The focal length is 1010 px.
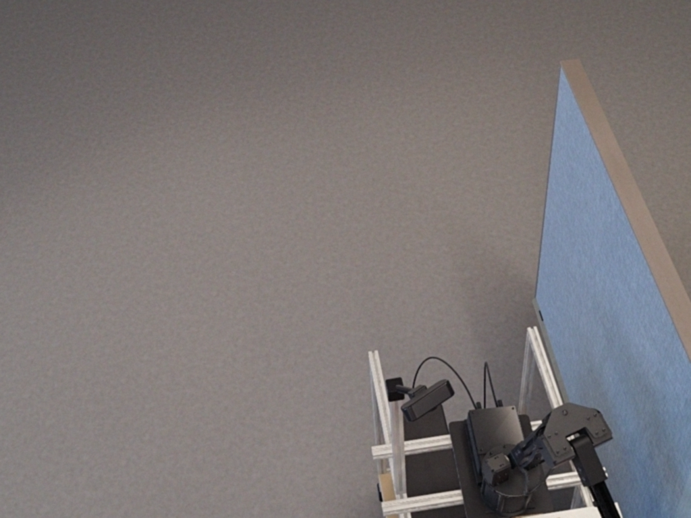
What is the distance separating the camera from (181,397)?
107.54 inches

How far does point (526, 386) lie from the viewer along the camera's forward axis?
2.174 meters

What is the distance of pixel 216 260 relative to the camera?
10.081 ft

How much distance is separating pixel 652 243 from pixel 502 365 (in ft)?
3.009

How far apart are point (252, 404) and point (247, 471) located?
20.6cm

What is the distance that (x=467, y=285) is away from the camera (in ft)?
9.629

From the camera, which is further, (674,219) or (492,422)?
(674,219)

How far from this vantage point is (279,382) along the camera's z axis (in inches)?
108.07

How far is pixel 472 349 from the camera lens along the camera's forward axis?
277.6 centimetres

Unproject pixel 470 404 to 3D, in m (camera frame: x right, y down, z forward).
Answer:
(0.329, 0.382, 2.654)

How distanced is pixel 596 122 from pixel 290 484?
3.783 feet

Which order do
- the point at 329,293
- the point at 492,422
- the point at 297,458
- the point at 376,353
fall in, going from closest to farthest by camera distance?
the point at 492,422
the point at 376,353
the point at 297,458
the point at 329,293

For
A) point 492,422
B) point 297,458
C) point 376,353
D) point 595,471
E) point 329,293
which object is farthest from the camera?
point 329,293

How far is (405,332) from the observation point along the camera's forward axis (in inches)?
111.55

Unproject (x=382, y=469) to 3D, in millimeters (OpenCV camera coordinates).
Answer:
(87, 490, 2355)

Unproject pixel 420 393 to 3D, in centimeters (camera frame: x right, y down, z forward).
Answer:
(11.2, 20.3, 152.3)

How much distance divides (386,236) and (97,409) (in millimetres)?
995

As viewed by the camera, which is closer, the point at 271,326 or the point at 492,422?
the point at 492,422

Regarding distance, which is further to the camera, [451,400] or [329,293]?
[329,293]

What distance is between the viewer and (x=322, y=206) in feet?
10.506

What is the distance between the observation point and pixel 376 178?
128.87 inches

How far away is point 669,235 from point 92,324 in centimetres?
172.2

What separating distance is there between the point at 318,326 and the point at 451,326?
1.225 ft
